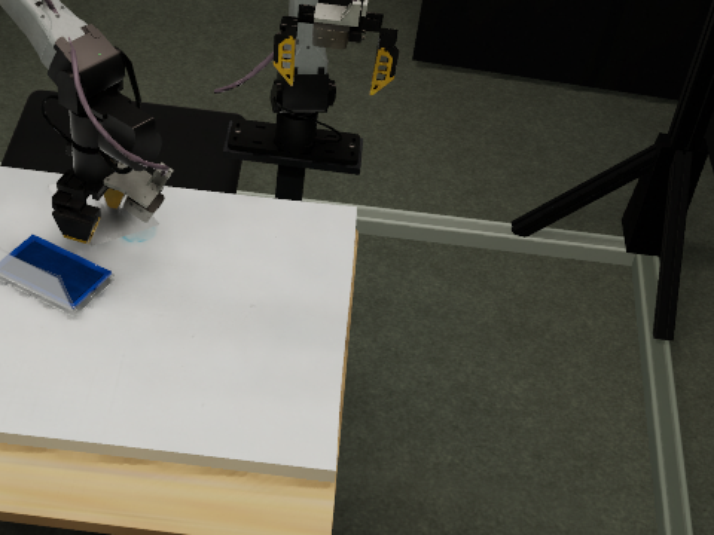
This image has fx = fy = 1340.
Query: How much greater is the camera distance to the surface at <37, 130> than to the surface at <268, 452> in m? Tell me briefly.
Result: Approximately 0.70 m.
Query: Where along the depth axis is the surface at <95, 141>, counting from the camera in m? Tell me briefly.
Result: The depth is 1.72 m.
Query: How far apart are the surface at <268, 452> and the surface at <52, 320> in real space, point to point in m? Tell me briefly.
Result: Somewhere around 0.35 m.
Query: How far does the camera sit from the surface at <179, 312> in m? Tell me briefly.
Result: Estimated at 1.75 m.
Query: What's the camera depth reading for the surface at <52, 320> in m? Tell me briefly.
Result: It's roughly 1.72 m from the lens.
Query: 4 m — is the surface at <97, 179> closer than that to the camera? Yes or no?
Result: Yes
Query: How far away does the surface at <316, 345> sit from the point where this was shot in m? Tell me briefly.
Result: Close to 1.73 m.
